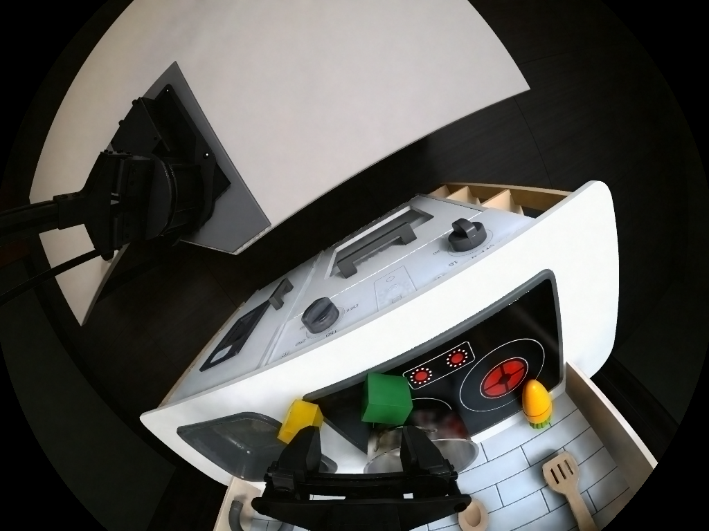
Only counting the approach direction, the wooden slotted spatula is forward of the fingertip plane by 2.6 cm.
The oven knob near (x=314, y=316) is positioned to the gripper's left.
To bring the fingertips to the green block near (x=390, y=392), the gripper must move 2.6 cm to the right, 0.8 cm up and 5.5 cm forward.
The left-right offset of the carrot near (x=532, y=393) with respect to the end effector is 18.9 cm to the right.
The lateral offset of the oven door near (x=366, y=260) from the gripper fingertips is 1.5 cm to the right.
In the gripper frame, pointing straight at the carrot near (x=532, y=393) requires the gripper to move down.
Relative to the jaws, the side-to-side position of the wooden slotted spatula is 22.5 cm to the right.
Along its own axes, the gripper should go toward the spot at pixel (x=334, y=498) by 3.8 cm to the left and 26.6 cm down.
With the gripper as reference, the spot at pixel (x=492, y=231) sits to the right.
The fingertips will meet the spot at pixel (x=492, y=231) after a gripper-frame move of 13.8 cm to the right, 15.0 cm up and 8.9 cm forward.
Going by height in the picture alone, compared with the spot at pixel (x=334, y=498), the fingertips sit higher.
